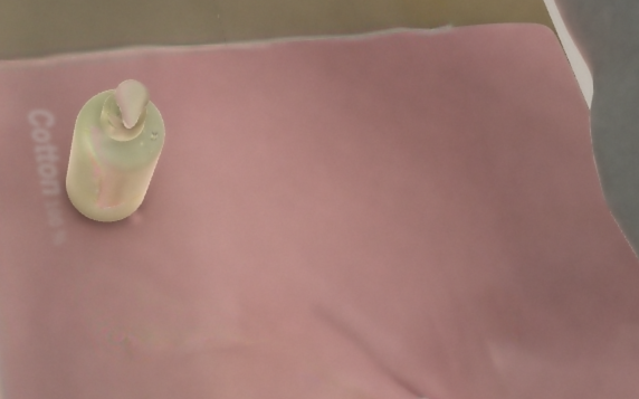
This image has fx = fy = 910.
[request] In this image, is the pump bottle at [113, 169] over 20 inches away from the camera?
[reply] Yep.
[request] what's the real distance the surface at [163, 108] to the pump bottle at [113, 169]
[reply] Close to 6.9 inches.
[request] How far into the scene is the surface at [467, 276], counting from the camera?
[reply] The camera is 35.4 inches from the surface at [467, 276].
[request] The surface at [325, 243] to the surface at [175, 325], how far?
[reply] Close to 6.6 inches.
